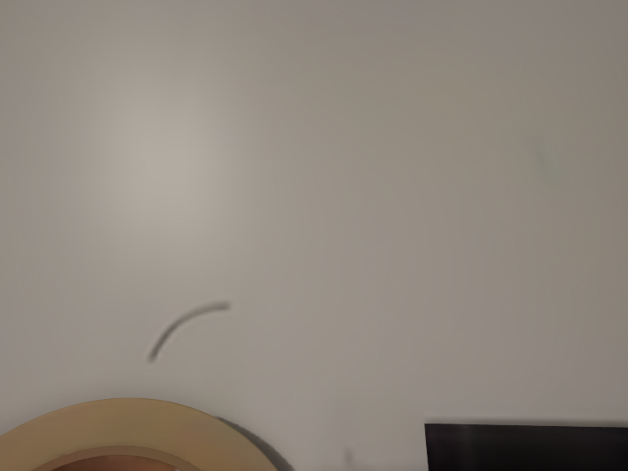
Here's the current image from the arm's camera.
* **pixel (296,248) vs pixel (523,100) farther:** pixel (523,100)
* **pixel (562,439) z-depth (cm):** 22.1
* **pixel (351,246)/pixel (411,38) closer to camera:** pixel (351,246)
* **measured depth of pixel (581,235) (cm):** 27.9
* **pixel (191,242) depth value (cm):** 27.1
